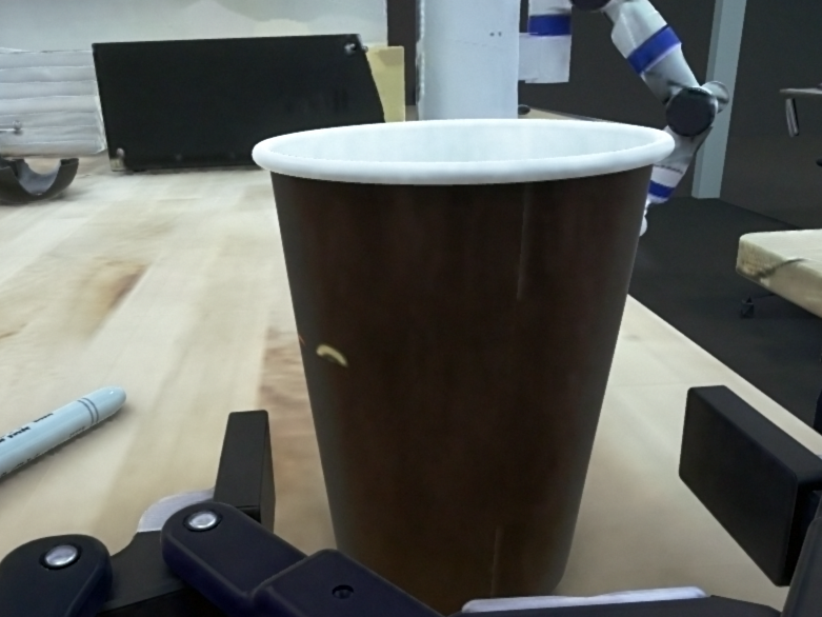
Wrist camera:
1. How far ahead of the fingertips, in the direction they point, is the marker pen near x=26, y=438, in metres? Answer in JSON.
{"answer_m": 0.081}
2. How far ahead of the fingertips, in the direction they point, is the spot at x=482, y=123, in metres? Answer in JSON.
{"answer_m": 0.058}
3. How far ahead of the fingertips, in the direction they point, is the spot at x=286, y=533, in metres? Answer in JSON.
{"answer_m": 0.033}
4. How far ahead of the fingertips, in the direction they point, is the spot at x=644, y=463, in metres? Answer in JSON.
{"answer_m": 0.059}
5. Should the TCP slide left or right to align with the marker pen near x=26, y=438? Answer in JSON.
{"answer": "left"}
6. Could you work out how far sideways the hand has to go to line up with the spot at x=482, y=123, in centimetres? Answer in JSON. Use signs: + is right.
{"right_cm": 1.2}
